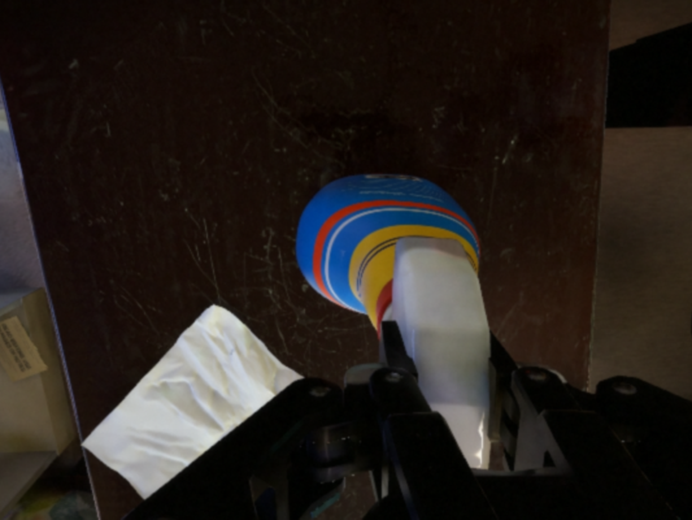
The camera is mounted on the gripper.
farther item, the leaflet at (14, 358) vs point (108, 473) - the leaflet at (14, 358)
nearer of point (531, 238) and point (256, 416) - point (256, 416)
spatial distance the leaflet at (14, 358) to point (196, 146) - 43 inches
